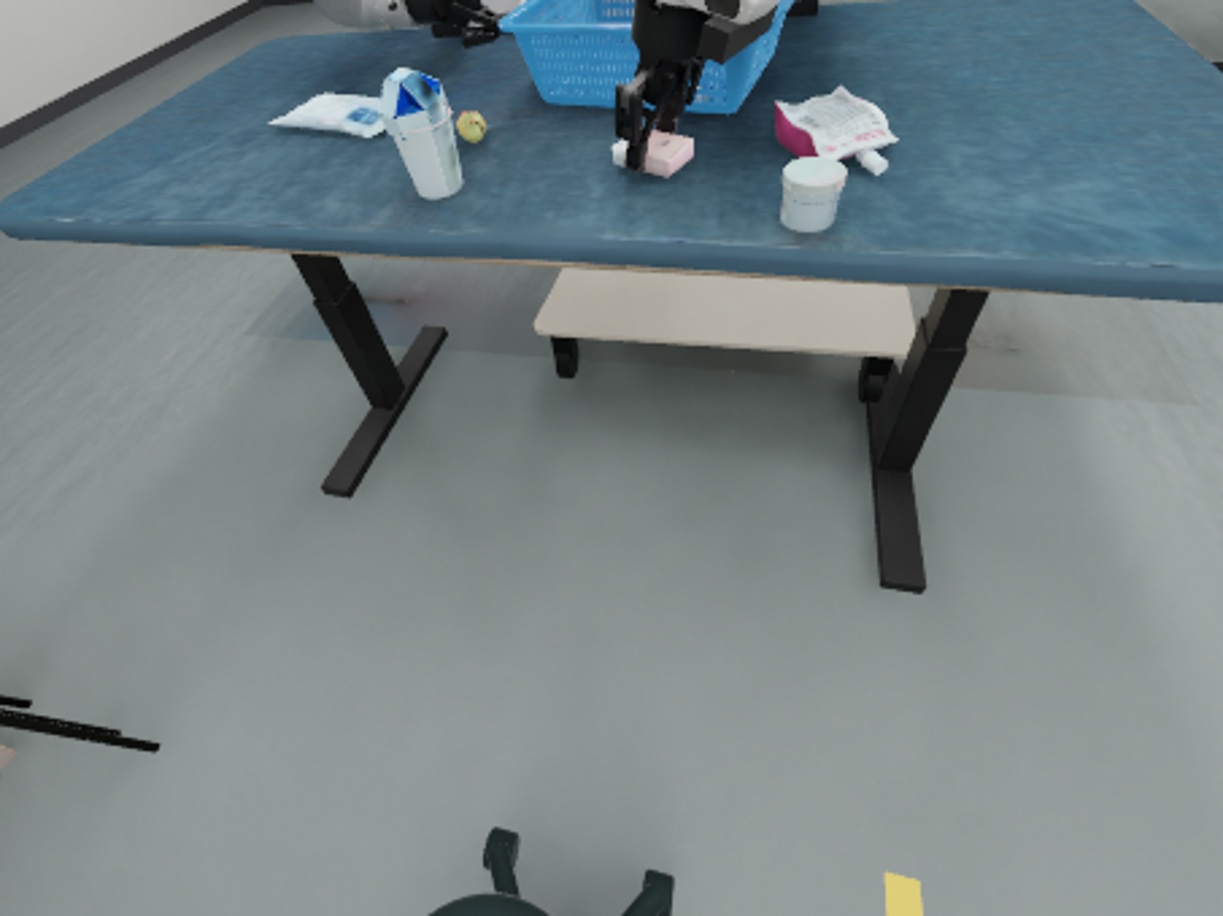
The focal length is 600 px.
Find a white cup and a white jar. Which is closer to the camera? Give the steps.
White cup: at (430, 168), depth ≈ 65.1 cm
White jar: at (805, 220), depth ≈ 54.0 cm
Depths: 54.0 < 65.1
Closer to the camera: white jar
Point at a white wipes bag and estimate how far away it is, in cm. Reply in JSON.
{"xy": [360, 109], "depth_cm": 84.3}
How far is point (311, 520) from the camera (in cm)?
131.1
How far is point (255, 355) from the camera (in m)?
1.734
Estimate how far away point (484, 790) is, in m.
0.923
